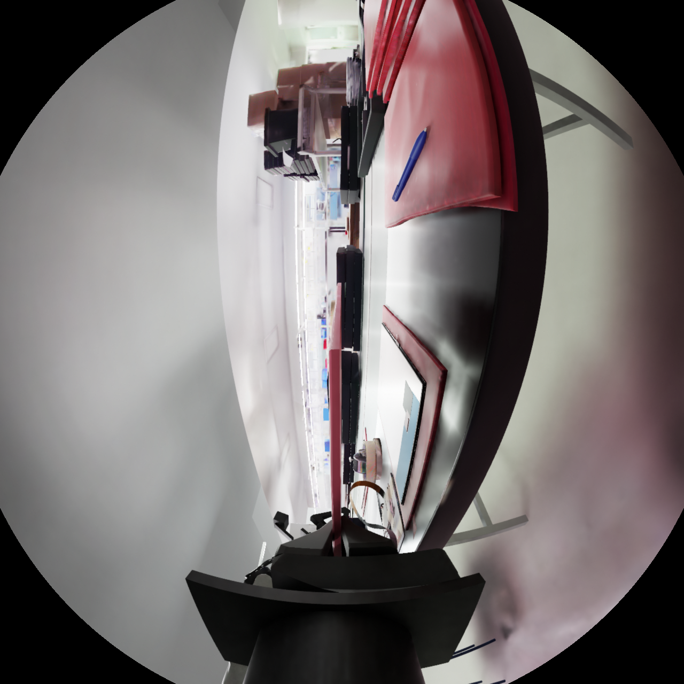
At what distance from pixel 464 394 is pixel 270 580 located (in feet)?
1.381

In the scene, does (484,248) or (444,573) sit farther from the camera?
(484,248)

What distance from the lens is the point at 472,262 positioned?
0.442ft

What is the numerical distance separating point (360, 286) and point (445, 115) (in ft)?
3.123

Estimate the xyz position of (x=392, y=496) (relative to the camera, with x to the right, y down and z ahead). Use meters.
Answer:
(0.072, 0.220, 0.325)

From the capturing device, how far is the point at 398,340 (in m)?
0.328

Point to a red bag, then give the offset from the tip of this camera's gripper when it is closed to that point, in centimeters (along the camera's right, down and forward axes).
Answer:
(468, 155), offset (6.8, -22.2, -4.8)

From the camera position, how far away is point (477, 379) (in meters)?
0.132

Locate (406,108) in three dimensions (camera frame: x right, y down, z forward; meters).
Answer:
(0.066, -0.238, 0.187)

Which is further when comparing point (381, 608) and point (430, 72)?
point (430, 72)

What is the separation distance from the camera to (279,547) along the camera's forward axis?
84 mm

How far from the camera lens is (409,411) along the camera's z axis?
0.248m

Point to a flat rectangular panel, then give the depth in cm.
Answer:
(388, 508), 32.3 cm

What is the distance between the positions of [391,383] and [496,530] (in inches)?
39.20

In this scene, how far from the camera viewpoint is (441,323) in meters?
0.189

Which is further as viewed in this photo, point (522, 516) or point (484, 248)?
point (522, 516)

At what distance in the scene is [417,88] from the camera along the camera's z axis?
14.5 centimetres

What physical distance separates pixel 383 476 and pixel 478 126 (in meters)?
0.488

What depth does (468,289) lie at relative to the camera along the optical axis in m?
0.143
